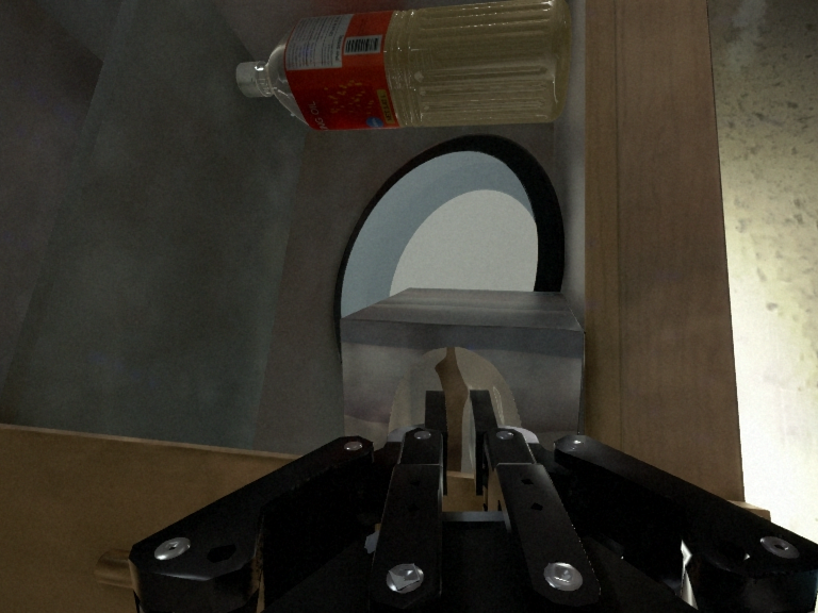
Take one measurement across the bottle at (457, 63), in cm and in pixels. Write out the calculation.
True size ≈ 28.1 cm
Opposite edges: (255, 71), (570, 59)
Apparent size = √((570 - 255)² + (71 - 59)²) = 315 px
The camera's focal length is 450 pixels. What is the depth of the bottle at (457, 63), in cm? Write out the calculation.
Depth = focal length · true size / apparent size = 450 · 28.1 / 315 = 40.1 cm
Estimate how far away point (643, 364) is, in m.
0.21
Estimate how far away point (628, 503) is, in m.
0.11
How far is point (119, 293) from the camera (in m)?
0.34
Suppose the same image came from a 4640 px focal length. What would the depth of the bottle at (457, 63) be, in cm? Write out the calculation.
Depth = focal length · true size / apparent size = 4640 · 28.1 / 315 = 413.9 cm
